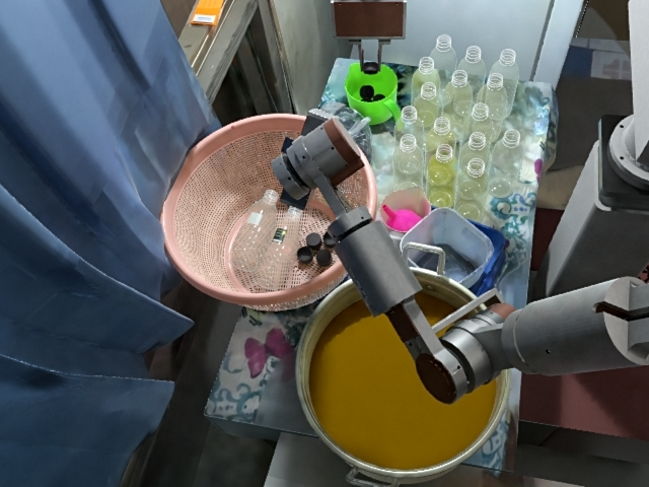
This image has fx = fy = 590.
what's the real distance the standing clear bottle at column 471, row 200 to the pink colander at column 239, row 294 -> About 485 millimeters.
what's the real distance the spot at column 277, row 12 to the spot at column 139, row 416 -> About 993 millimeters.
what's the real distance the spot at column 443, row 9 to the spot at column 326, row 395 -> About 1045 millimeters.
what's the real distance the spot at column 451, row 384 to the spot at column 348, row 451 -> About 290 millimeters.
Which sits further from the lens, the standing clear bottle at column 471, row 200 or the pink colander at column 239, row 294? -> The standing clear bottle.
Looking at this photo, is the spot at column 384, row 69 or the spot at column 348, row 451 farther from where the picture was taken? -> The spot at column 384, row 69.
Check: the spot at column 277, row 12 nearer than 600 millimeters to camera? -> No.
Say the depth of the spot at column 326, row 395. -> About 967 millimeters.
